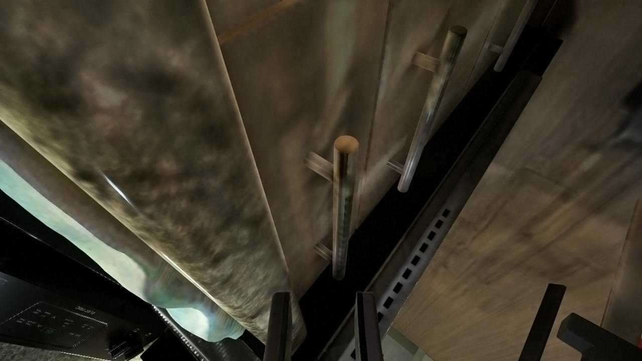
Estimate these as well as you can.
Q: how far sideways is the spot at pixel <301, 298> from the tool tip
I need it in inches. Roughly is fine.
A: About 1 in left.
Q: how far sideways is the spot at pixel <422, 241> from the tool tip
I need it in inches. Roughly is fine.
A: About 5 in right.
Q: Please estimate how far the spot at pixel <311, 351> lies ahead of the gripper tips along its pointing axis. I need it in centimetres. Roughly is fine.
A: 8 cm or so.
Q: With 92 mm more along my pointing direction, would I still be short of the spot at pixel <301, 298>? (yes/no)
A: Yes.
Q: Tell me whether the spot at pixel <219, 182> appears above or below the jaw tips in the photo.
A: The spot at pixel <219, 182> appears above the jaw tips in the photo.
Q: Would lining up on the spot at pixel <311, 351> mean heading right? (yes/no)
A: No.
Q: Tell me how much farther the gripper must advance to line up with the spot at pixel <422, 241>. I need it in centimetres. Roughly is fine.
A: About 20 cm, forward only.
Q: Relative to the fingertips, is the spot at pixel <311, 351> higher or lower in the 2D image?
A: The spot at pixel <311, 351> is lower in the 2D image.
